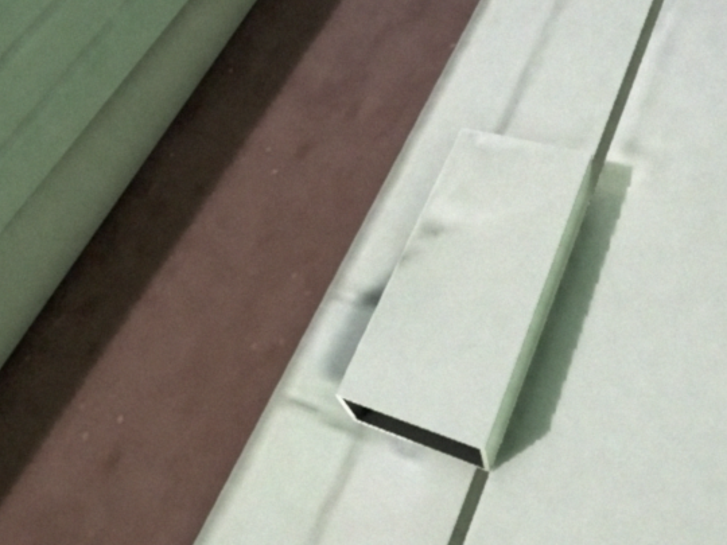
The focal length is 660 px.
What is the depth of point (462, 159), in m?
0.196
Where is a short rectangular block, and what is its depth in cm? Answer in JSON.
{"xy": [423, 369], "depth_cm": 16.6}
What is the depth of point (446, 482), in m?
0.173
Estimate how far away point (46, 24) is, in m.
0.239
